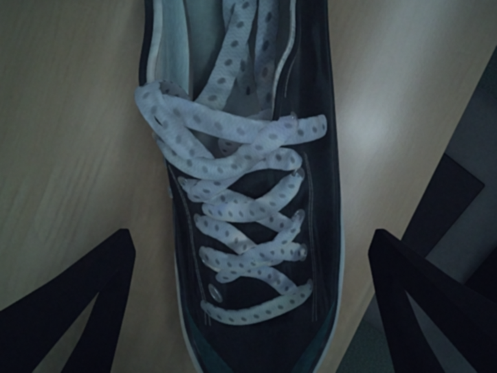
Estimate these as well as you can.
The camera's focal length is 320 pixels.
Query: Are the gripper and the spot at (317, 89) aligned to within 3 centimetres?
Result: no
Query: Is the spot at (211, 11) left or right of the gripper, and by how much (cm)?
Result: It's 1.7 centimetres to the left.
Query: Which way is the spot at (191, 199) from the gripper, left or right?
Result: Left, no doubt.
